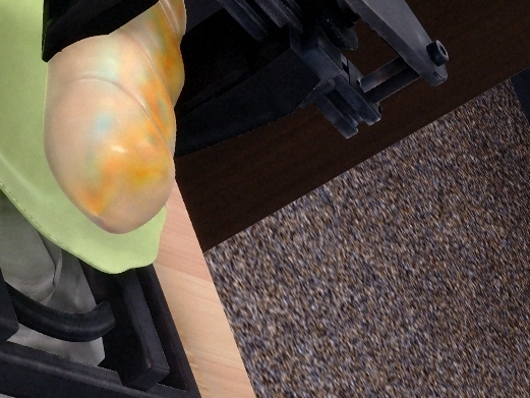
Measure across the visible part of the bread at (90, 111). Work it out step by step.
Physical span ≈ 2.9 cm
Edge pixels: (43, 108), (175, 119)
Apparent span = √((175 − 43)² + (119 − 108)²) = 132 px
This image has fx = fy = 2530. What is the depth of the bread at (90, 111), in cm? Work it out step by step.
Depth = focal length × physical span / apparent span = 2530 × 2.9 / 132 = 55.6 cm
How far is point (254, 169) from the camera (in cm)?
134.3
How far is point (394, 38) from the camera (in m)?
0.559
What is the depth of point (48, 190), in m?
0.597
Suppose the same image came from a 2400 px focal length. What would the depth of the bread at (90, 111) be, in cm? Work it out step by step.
Depth = focal length × physical span / apparent span = 2400 × 2.9 / 132 = 52.7 cm
